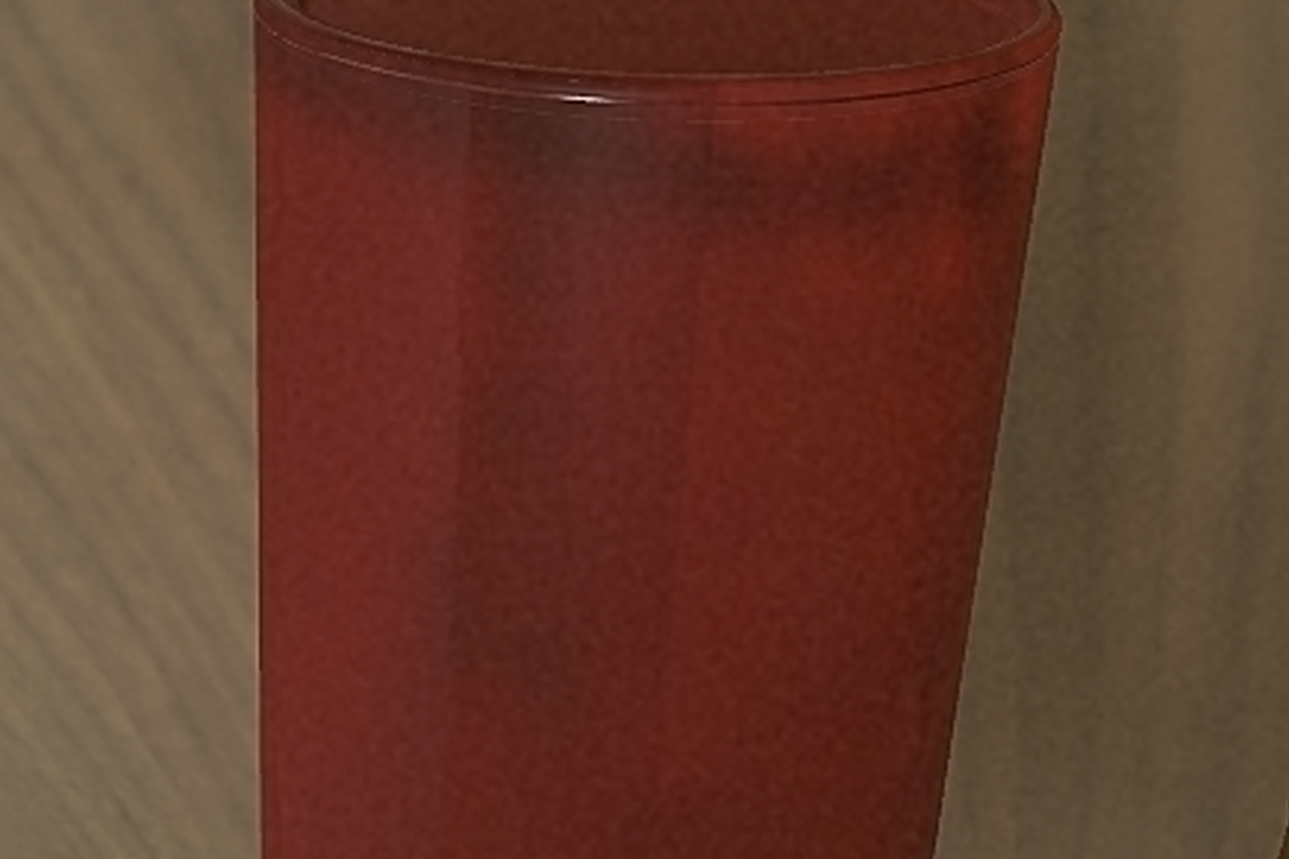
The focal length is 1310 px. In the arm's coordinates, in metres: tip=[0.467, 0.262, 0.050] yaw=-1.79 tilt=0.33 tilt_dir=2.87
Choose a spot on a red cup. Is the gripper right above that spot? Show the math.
Red cup: at (722, 516)
Spot straight below the gripper: (551, 528)
Offset right in the image ≈ 0.011 m
Offset up in the image ≈ 0.001 m
Image right, in the arm's axes = (cos(yaw), sin(yaw)) = (cos(-1.79), sin(-1.79)) = (-0.217, -0.976)
Image up, in the arm's axes = (-sin(yaw), cos(yaw)) = (0.976, -0.217)
Move = offset right × image right + offset up × image up = 0.011 × (-0.217, -0.976) + 0.001 × (0.976, -0.217) = (-0.001, -0.011) m
Target = tip + move = (0.467, 0.262) + (-0.001, -0.011) = (0.466, 0.251) m
Length of the move = √((-0.001)² + (-0.011)²) = 0.011 m
Lined up (within 0.02 m)? 0.011 < 0.02, so yes
